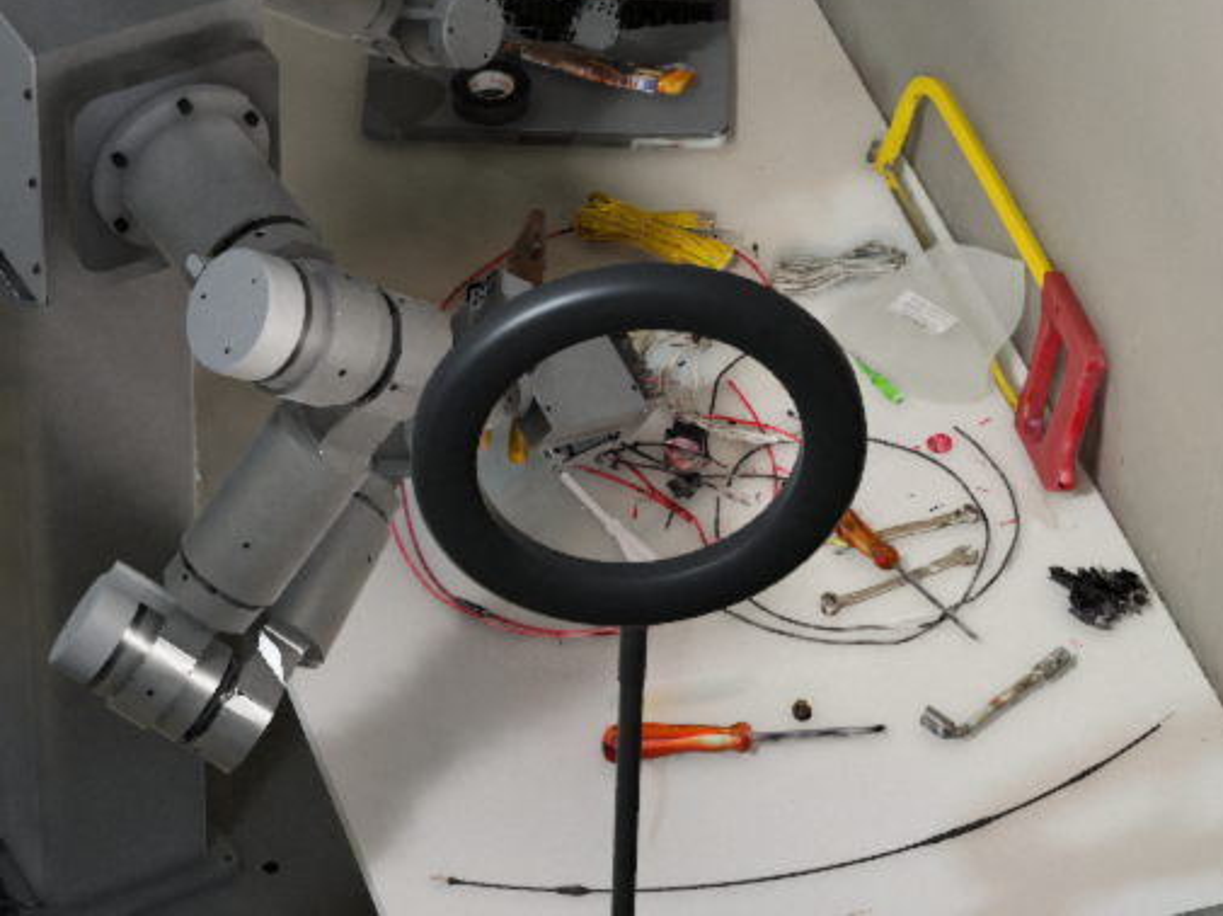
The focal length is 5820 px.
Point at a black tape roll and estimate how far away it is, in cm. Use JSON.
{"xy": [487, 76], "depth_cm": 487.4}
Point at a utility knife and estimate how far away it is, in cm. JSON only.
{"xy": [664, 78], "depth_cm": 487.7}
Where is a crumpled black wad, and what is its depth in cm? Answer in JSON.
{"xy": [1100, 607], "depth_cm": 443.6}
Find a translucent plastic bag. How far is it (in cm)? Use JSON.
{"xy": [919, 330], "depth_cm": 467.4}
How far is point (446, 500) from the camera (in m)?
3.568
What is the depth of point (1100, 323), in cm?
450.1
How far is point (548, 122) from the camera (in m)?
4.852
